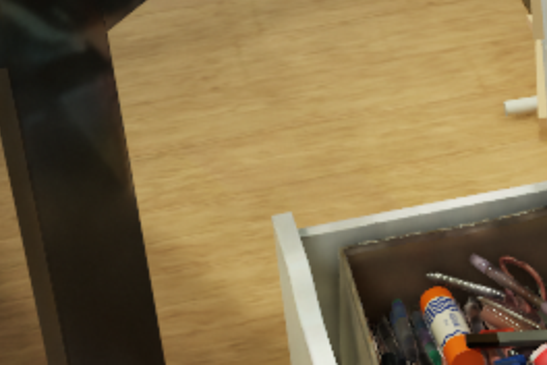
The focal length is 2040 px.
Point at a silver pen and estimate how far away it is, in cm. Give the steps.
Position in the image: (475, 289)
Edges: (427, 274), (505, 297)
Size in pixels = √((505 − 427)² + (297 − 274)²) = 81 px
True size ≈ 6.4 cm
Distance = focal length × true size ÷ size in pixels = 2040 × 6.4 ÷ 81 = 161.2 cm
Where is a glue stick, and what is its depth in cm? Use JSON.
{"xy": [440, 324], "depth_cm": 152.8}
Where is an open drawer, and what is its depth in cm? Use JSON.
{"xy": [297, 258], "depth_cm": 150.9}
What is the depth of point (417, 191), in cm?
247.6
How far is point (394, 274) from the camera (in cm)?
158.4
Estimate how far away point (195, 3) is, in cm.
300.5
